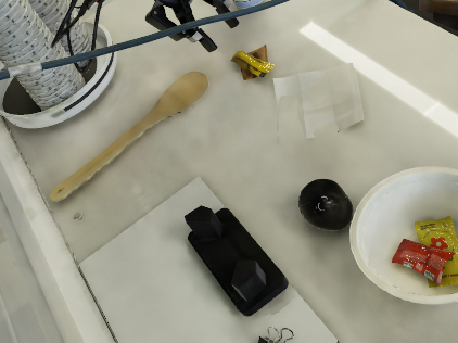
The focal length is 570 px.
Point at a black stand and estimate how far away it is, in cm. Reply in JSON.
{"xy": [252, 286], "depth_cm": 60.3}
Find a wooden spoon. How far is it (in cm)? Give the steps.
Pixel: (198, 86)
Endpoints: (56, 201), (205, 74)
Span in pixels = √((205 − 56)² + (201 − 74)²) = 196 px
Real span ≈ 29.5 cm
Depth = focal length × real span / span in pixels = 570 × 29.5 / 196 = 85.8 cm
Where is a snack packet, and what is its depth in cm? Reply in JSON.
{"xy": [256, 63], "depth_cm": 84.5}
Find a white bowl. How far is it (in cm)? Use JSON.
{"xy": [409, 204], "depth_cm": 62.1}
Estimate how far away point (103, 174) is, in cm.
84.0
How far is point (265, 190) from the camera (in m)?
0.724
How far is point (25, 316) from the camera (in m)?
0.512
